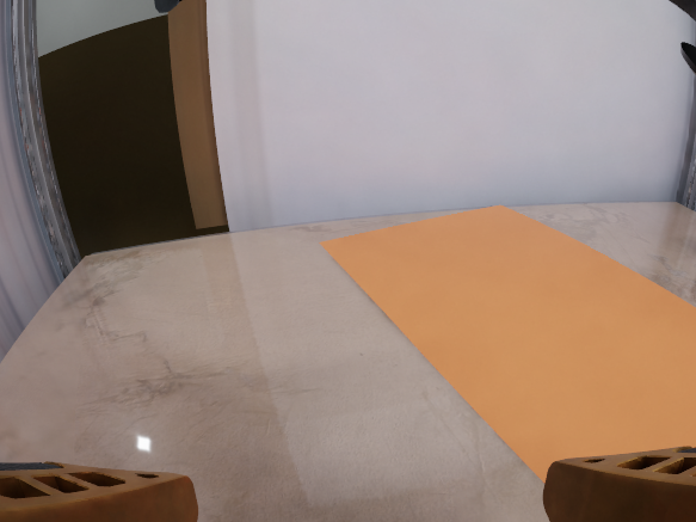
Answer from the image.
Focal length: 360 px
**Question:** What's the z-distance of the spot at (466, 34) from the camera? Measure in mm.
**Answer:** 418 millimetres

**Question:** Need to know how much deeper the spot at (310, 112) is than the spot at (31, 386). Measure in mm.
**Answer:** 255 millimetres

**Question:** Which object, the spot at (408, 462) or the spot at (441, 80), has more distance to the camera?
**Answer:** the spot at (441, 80)

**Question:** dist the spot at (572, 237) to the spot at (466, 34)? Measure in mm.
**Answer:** 314 millimetres

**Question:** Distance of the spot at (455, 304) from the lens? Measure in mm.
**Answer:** 279 millimetres

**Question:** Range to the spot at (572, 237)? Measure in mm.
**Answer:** 389 millimetres

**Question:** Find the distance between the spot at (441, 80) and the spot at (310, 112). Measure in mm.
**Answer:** 187 millimetres

